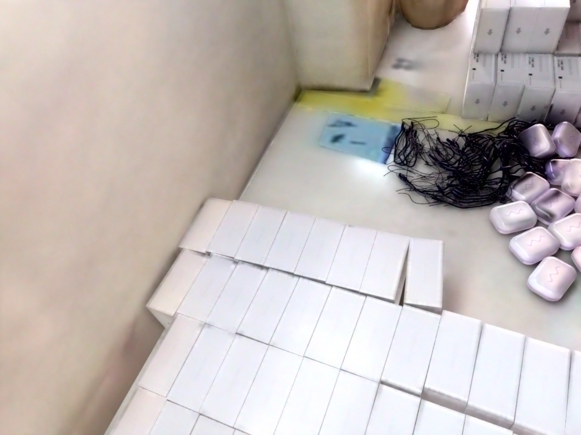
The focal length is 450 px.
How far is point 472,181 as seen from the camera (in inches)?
29.80

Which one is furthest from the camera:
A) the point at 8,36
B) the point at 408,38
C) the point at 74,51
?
the point at 408,38

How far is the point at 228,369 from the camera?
0.55 meters

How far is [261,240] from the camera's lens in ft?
2.18

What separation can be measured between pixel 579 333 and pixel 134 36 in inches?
26.63

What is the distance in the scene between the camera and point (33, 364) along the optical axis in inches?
18.87

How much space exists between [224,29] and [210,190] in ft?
0.82

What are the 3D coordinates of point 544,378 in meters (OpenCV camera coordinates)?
(0.278, 0.176, 0.491)

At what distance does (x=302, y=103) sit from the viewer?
98.3 cm

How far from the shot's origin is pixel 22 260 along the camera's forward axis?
440 millimetres

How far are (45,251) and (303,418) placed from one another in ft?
1.08

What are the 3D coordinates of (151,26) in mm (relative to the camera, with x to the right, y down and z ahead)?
(-166, -228, 536)

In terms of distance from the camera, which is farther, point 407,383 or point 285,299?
point 285,299

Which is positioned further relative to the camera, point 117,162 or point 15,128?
point 117,162

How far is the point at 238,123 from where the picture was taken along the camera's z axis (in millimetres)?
780

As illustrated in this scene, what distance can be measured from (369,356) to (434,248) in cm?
17.6

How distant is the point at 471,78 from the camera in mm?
815
